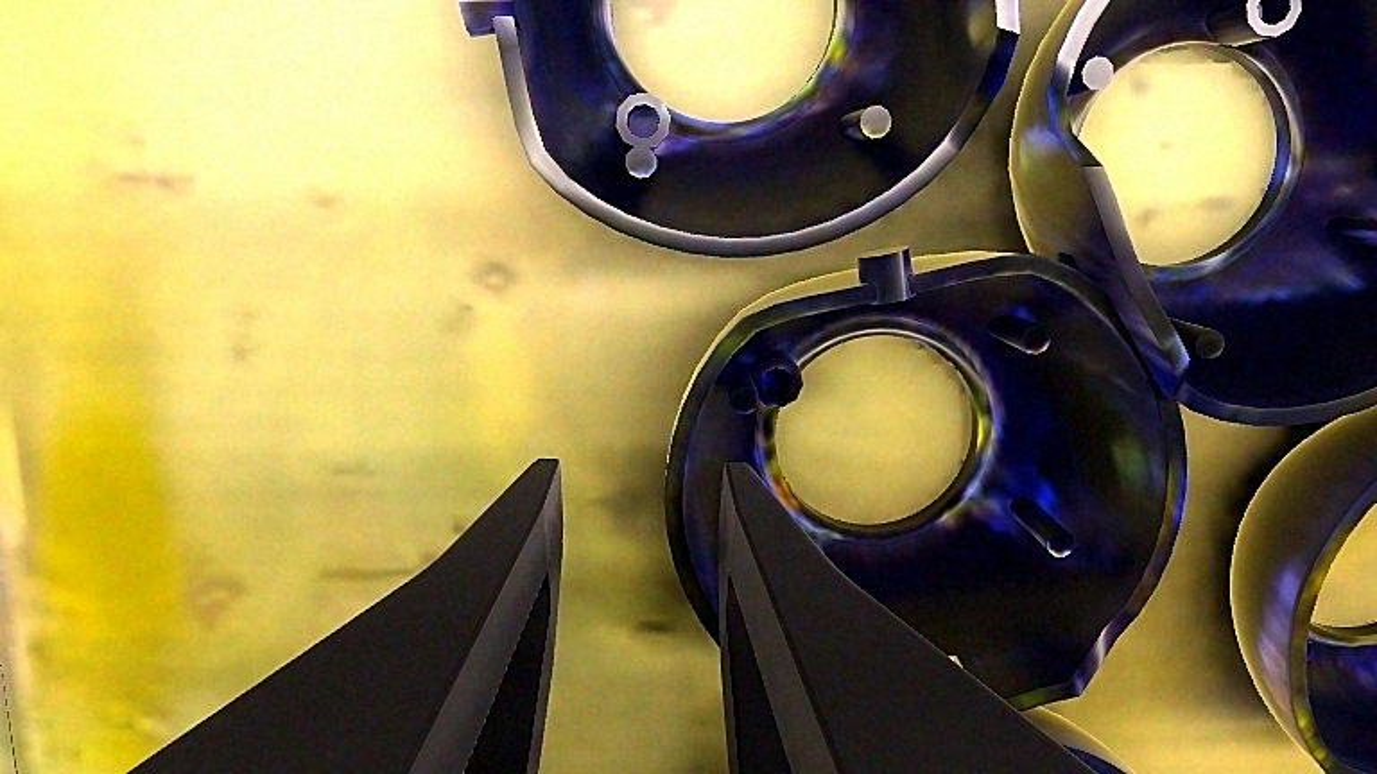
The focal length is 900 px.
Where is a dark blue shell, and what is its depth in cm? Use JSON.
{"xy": [857, 133], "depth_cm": 11.7}
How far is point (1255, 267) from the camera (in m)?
0.138
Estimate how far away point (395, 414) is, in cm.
14.5
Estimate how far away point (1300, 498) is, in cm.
12.6
